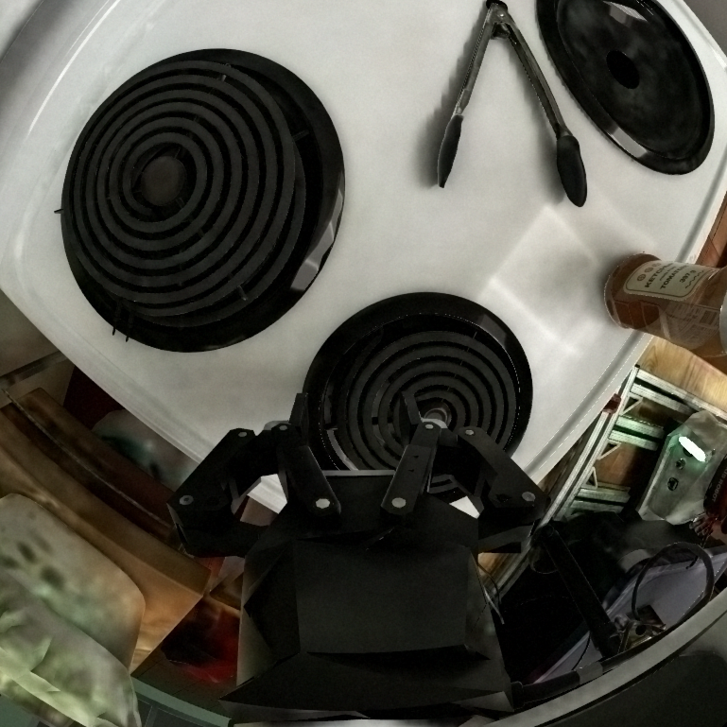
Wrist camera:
how far between the mottled container at <65, 639> and the ketchup bottle at <695, 313>
Answer in inches.
Answer: 22.3 in
how far away is the spot at pixel <377, 325> from the camera in this shot
Answer in inches.
Answer: 10.4 in
Of the two, the mottled container at <65, 639> and the ketchup bottle at <695, 313>, which one is farther back?
Answer: The mottled container
What's the camera depth reading for the spot at pixel <504, 153>? Answer in inches.
Answer: 9.3 in
